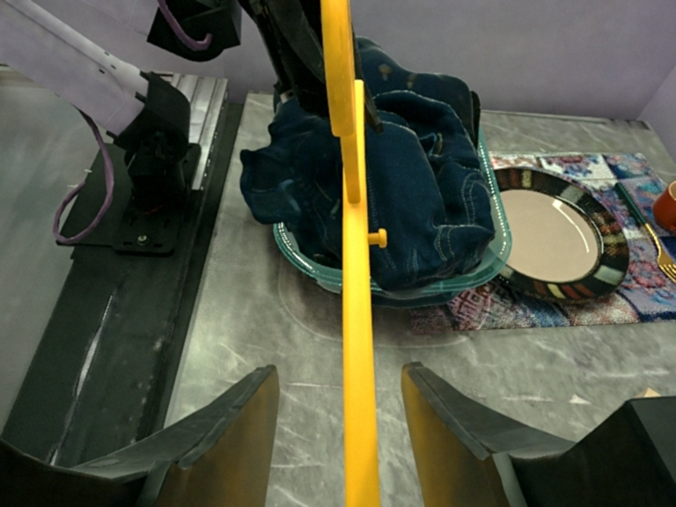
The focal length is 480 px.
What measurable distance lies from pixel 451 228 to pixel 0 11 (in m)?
0.43

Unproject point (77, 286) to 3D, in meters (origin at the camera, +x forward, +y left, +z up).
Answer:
(0.534, 0.291, -0.037)

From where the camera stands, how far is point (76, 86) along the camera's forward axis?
18.35 inches

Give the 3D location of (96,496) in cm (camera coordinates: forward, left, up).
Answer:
(5.1, 2.6, -2.6)

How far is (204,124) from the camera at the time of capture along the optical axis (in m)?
0.74

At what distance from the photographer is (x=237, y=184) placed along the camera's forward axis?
65.9 centimetres

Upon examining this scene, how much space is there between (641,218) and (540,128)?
0.23 m

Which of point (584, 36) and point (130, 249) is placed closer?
point (130, 249)

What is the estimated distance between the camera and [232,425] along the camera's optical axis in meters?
0.10

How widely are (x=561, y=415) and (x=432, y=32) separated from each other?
57.3cm

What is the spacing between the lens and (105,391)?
0.47 m

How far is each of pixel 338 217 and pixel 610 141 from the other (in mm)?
578

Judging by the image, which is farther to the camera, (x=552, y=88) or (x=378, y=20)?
(x=552, y=88)

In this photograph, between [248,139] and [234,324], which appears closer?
[234,324]

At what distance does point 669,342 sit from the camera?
568 millimetres

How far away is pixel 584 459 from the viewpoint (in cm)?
4.2

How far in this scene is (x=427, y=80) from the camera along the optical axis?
1.986 ft
